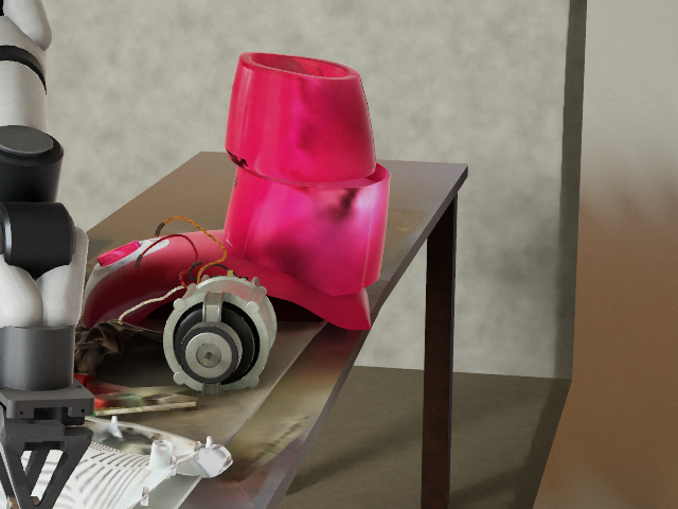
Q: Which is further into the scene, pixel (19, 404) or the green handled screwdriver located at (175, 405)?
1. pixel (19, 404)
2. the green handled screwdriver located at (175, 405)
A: 2
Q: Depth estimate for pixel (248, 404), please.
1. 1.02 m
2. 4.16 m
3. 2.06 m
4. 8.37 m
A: 3
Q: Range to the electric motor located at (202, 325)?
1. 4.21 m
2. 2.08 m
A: 2
